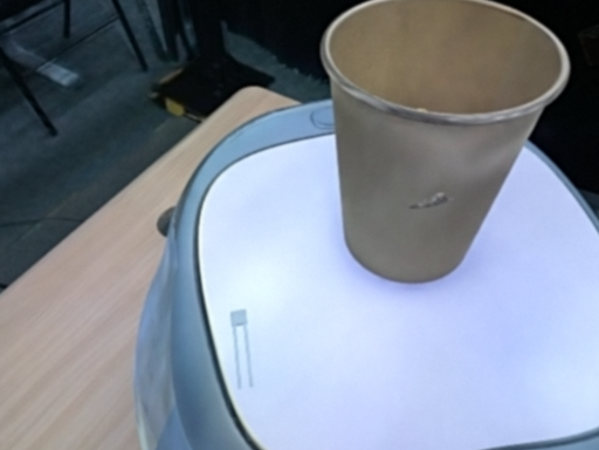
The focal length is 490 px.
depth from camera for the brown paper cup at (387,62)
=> The depth is 17.7 centimetres.
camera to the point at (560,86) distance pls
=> I'd estimate 12.6 centimetres.
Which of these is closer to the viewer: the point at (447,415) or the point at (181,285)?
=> The point at (447,415) is closest.
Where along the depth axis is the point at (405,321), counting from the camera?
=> It's about 18.0 centimetres away.
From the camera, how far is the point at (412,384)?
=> The depth is 16.7 centimetres.
